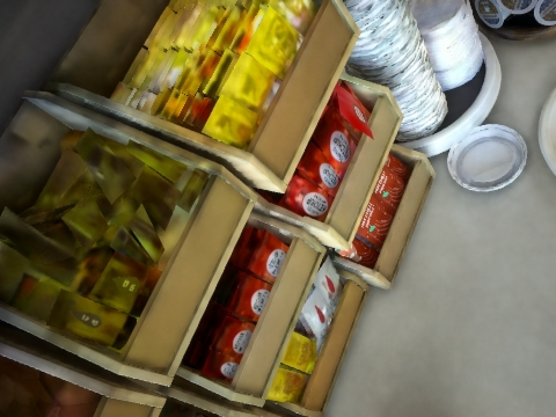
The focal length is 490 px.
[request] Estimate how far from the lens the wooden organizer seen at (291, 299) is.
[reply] 48.0 cm
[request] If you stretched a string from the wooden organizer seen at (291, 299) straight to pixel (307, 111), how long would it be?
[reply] 18.4 cm
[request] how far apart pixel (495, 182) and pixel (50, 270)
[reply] 47.9 cm
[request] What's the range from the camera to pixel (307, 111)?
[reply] 40.4 cm
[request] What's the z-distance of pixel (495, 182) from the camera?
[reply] 57.6 cm
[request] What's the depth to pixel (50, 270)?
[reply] 36.9 cm
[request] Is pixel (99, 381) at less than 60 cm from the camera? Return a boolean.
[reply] true
